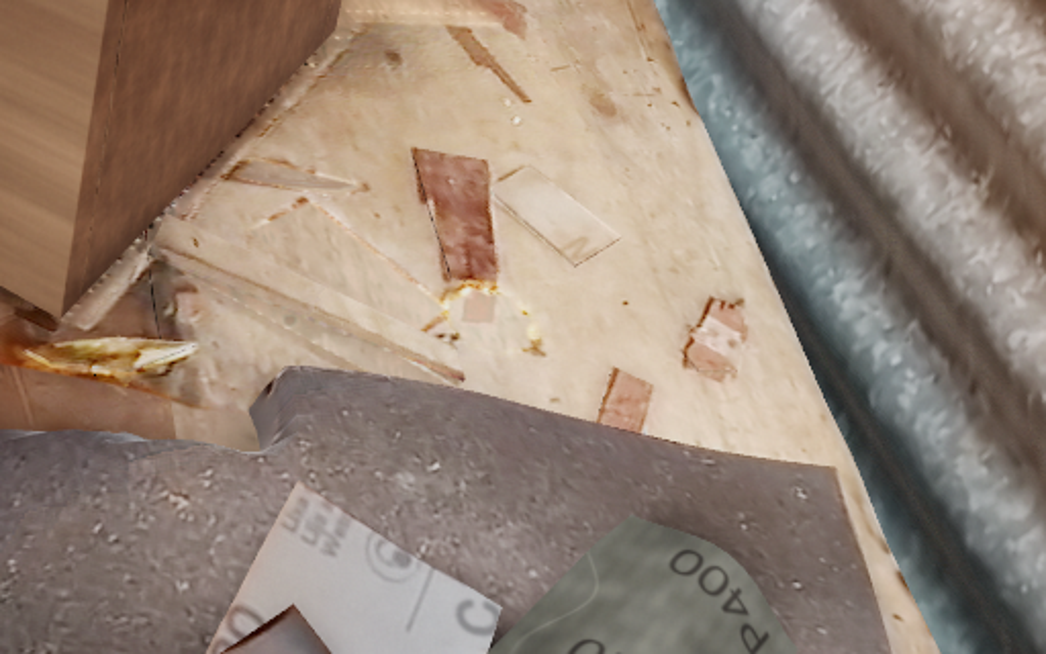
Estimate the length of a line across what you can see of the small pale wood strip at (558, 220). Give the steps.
Actual size ≈ 4.5 cm
Edge pixels: (507, 179), (600, 253)
Size in the image = √((600 - 507)² + (253 - 179)²) = 119 px
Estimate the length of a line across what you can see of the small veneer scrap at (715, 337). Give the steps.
Actual size ≈ 1.9 cm
Edge pixels: (692, 326), (741, 350)
Size in the image = √((741 - 692)² + (350 - 326)²) = 55 px
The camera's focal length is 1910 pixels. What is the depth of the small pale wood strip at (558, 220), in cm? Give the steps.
Depth = focal length · actual size / size in the image = 1910 · 4.5 / 119 = 72.2 cm
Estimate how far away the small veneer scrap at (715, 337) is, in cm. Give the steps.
Depth = focal length · actual size / size in the image = 1910 · 1.9 / 55 = 66.0 cm
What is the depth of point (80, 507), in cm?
52.6
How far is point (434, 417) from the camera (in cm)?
57.9
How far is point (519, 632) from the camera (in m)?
0.540
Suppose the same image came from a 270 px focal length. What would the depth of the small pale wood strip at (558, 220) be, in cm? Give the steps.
Depth = focal length · actual size / size in the image = 270 · 4.5 / 119 = 10.2 cm
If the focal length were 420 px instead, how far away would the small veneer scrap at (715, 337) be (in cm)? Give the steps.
Depth = focal length · actual size / size in the image = 420 · 1.9 / 55 = 14.5 cm
